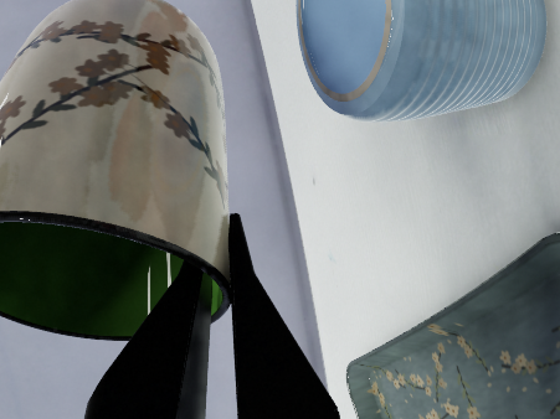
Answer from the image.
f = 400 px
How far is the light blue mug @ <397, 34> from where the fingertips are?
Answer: 9.4 centimeters
